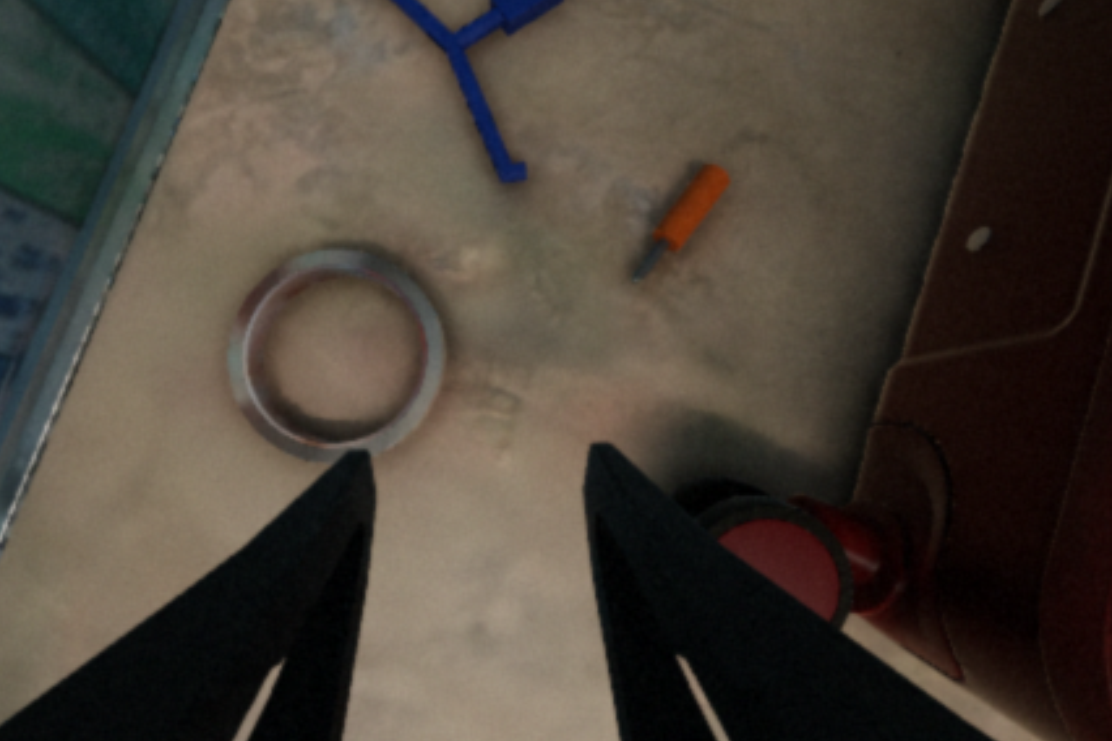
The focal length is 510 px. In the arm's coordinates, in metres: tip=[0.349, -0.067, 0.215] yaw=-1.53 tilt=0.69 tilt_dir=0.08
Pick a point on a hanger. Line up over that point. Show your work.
Hanger: pixel (510, 14)
Spot straight below the gripper: (491, 439)
Error right in the image ≈ 0.011 m
Error up in the image ≈ 0.194 m
Image right, in the arm's axes = (cos(yaw), sin(yaw)) = (cos(-1.53), sin(-1.53)) = (0.041, -0.999)
Image up, in the arm's axes = (-sin(yaw), cos(yaw)) = (0.999, 0.041)
Move = error right × image right + error up × image up = 0.011 × (0.041, -0.999) + 0.194 × (0.999, 0.041) = (0.194, -0.003) m
Target = tip + move = (0.349, -0.067) + (0.194, -0.003) = (0.543, -0.070) m
Distance to move = √(0.194² + (-0.003)²) = 0.194 m
Lined up to begin with (within 0.02 m)? 0.194 ≥ 0.02, so no
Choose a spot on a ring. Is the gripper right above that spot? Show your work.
Ring: pixel (335, 264)
Spot straight below the gripper: (491, 439)
Error right in the image ≈ -0.066 m
Error up in the image ≈ 0.076 m
Image right, in the arm's axes = (cos(yaw), sin(yaw)) = (cos(-1.53), sin(-1.53)) = (0.041, -0.999)
Image up, in the arm's axes = (-sin(yaw), cos(yaw)) = (0.999, 0.041)
Move = error right × image right + error up × image up = -0.066 × (0.041, -0.999) + 0.076 × (0.999, 0.041) = (0.073, 0.069) m
Target = tip + move = (0.349, -0.067) + (0.073, 0.069) = (0.422, 0.002) m
Distance to move = √(0.073² + 0.069²) = 0.100 m
Lined up (within 0.02 m)? 0.100 ≥ 0.02, so no
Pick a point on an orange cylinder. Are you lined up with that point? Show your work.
Orange cylinder: pixel (666, 233)
Spot straight below the gripper: (491, 439)
Error right in the image ≈ 0.077 m
Error up in the image ≈ 0.087 m
Image right, in the arm's axes = (cos(yaw), sin(yaw)) = (cos(-1.53), sin(-1.53)) = (0.041, -0.999)
Image up, in the arm's axes = (-sin(yaw), cos(yaw)) = (0.999, 0.041)
Move = error right × image right + error up × image up = 0.077 × (0.041, -0.999) + 0.087 × (0.999, 0.041) = (0.090, -0.073) m
Target = tip + move = (0.349, -0.067) + (0.090, -0.073) = (0.439, -0.140) m
Distance to move = √(0.090² + (-0.073)²) = 0.116 m
Lined up (within 0.02 m)? 0.116 ≥ 0.02, so no
